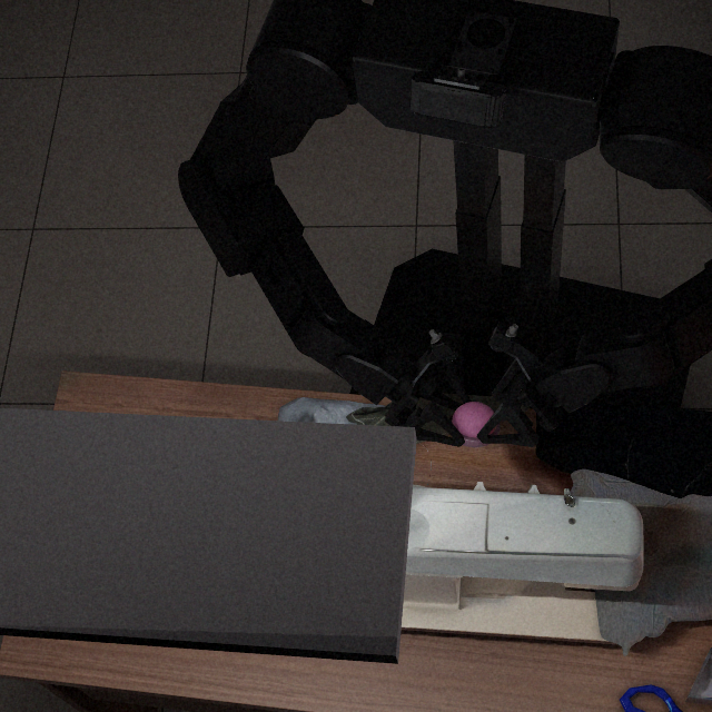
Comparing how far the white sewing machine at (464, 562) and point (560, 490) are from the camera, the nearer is the white sewing machine at (464, 562).
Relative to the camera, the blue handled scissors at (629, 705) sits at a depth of 1.6 metres.
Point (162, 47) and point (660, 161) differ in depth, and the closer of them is point (660, 161).
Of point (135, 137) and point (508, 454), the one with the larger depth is point (135, 137).
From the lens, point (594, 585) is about 1.5 metres away.
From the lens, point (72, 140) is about 3.1 metres away.
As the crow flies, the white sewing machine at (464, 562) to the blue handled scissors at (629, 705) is 0.3 metres.
